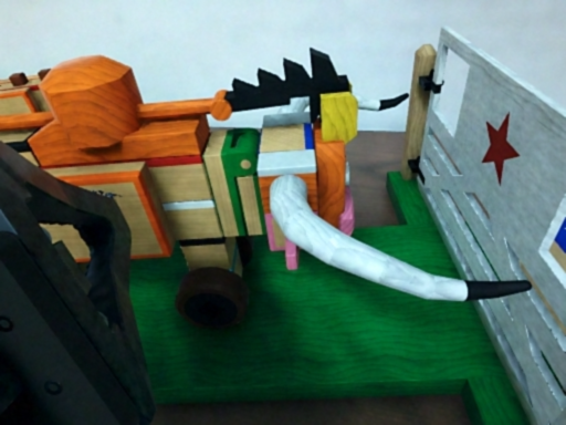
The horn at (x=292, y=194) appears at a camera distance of 0.178 meters.
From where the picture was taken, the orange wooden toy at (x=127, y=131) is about 0.203 meters away.
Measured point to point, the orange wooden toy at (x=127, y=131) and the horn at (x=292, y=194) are 0.100 meters apart.
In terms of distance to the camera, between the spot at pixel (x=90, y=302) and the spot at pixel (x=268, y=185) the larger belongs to the spot at pixel (x=268, y=185).
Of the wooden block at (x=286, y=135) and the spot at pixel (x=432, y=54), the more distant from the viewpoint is the spot at pixel (x=432, y=54).
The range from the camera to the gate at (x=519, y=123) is 0.192 meters.
